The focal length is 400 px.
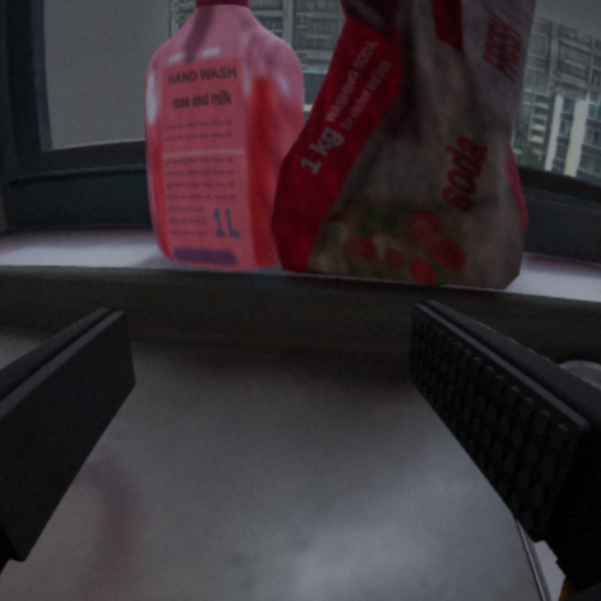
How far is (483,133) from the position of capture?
0.730ft

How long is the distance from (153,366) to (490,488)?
226 mm

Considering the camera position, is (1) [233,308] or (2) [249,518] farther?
(1) [233,308]

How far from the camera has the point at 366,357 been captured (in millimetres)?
277

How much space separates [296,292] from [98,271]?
0.15 metres

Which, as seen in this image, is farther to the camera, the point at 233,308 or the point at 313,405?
the point at 233,308

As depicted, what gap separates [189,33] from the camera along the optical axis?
208 mm

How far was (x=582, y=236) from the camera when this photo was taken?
33.5 cm

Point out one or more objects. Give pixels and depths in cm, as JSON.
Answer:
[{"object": "pink pump bottle", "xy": [224, 62], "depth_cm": 20.6}]

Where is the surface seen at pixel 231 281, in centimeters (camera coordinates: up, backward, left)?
(1.3, -26.3, 4.6)

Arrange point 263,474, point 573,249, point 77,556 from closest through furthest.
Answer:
point 77,556
point 263,474
point 573,249

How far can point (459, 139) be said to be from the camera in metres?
0.21

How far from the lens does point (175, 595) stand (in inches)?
5.11

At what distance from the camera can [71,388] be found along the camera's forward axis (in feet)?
0.20

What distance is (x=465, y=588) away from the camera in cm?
13.5

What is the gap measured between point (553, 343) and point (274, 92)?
26.2cm

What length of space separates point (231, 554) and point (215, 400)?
0.10 meters

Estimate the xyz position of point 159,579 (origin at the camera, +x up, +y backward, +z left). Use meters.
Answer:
(-0.120, -0.135, 0.060)
